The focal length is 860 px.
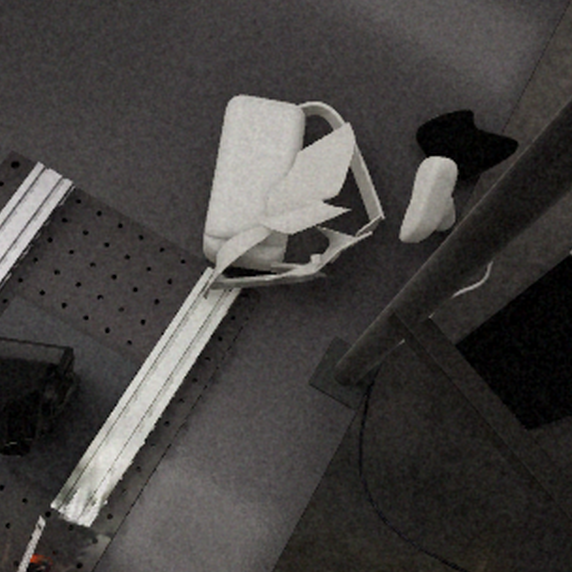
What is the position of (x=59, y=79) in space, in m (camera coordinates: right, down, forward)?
(-0.246, -0.224, 0.970)

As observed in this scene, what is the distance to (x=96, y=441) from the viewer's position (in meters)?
0.828

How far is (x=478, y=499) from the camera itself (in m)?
1.711

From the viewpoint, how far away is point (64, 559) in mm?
813

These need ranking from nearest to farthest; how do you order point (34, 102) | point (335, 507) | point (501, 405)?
point (501, 405), point (34, 102), point (335, 507)

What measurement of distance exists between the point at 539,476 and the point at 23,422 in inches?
15.41

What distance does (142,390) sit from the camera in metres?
0.852

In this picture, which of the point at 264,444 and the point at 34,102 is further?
the point at 34,102

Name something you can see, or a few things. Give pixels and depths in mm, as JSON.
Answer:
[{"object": "hand controller", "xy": [437, 183], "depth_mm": 840}, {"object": "headset", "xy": [262, 158], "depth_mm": 880}]

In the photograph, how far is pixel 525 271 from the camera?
73.50 inches

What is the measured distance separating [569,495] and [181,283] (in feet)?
1.514

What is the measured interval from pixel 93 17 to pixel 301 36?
23.6cm

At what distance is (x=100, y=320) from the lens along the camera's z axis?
0.882 meters

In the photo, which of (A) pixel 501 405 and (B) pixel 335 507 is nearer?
(A) pixel 501 405

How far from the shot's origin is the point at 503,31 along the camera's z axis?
105.2 cm

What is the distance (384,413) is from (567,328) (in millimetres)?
561

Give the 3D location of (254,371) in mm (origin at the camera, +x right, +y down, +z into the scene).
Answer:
(-31, 89, 896)

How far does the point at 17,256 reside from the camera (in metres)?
0.873
